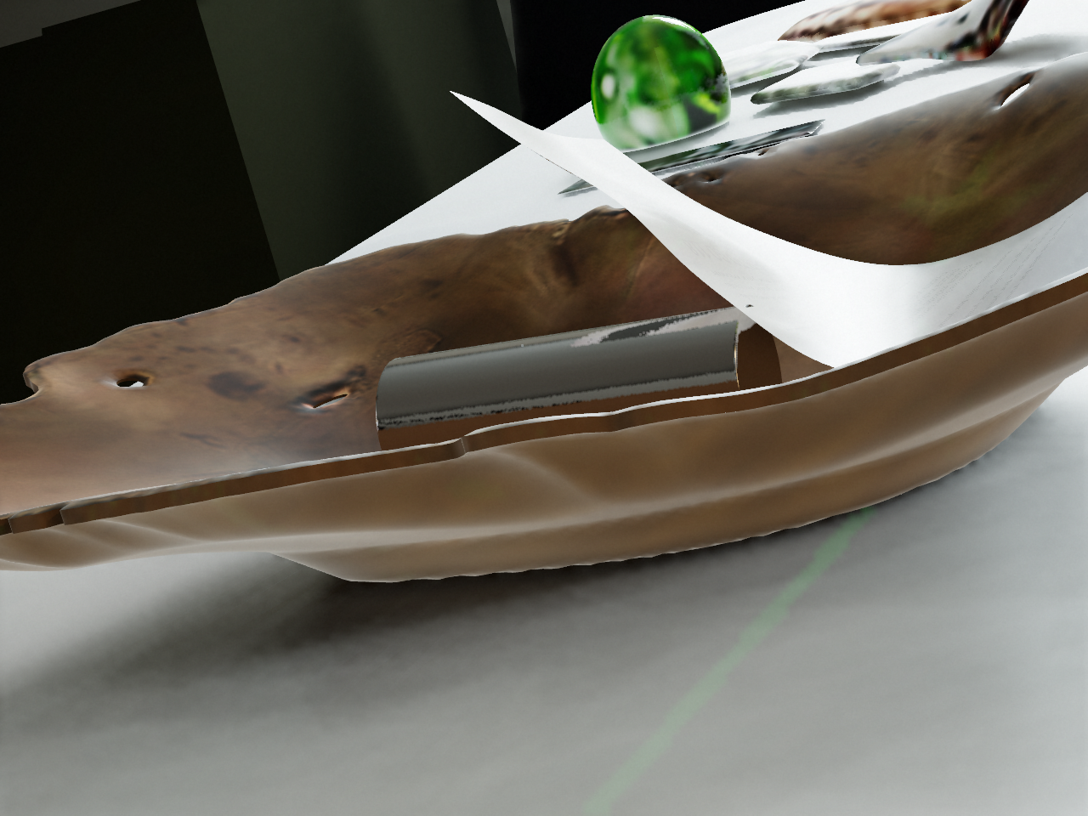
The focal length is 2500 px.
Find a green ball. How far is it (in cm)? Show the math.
Location: (643, 104)
Endpoints: (590, 97), (721, 61)
Size in the image = √((721 − 590)² + (97 − 61)²) = 136 px
Physical size ≈ 6.1 cm
Distance from the camera = focal length × physical size ÷ size in the image = 2500 × 6.1 ÷ 136 = 112.1 cm
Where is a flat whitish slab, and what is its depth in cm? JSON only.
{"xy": [792, 87], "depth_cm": 112.3}
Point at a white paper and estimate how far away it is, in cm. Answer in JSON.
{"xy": [762, 273], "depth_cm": 52.8}
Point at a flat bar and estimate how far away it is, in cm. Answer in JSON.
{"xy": [741, 147], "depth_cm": 101.8}
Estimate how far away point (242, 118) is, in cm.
204.8
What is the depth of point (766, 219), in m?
0.581
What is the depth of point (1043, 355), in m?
0.404
